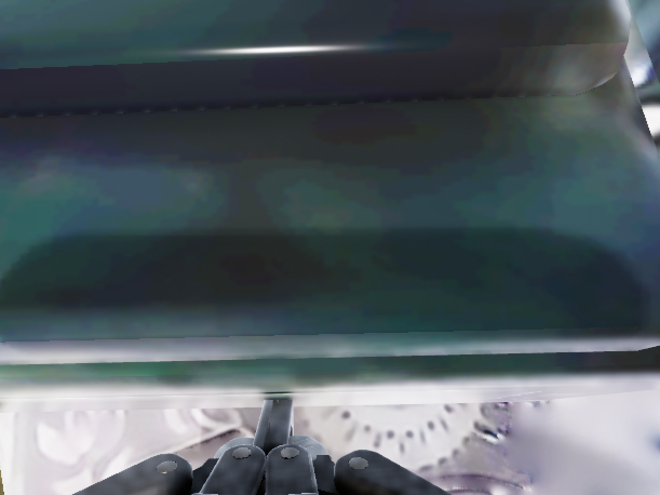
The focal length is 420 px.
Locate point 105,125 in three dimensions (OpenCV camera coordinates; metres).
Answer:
(-0.054, -0.029, 0.101)

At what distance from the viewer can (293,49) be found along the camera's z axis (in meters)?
0.092

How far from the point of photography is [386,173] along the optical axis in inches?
3.76

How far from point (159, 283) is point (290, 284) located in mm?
27

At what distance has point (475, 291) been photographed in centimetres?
8.5

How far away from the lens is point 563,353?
99 mm

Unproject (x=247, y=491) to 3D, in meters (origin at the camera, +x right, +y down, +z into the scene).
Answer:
(-0.019, 0.057, 0.096)

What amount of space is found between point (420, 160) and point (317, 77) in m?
0.030

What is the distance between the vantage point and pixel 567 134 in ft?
0.325

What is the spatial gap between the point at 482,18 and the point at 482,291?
0.188 ft

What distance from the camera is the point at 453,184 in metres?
0.094

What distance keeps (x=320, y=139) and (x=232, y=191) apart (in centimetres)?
2.4

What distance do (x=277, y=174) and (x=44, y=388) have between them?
0.079 m

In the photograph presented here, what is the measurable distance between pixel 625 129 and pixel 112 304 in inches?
4.66

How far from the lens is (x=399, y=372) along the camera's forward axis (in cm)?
10.0

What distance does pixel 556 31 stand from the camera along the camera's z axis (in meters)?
0.093

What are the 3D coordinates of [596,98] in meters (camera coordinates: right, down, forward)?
(0.062, -0.035, 0.103)

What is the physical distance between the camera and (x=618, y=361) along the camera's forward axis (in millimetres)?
99
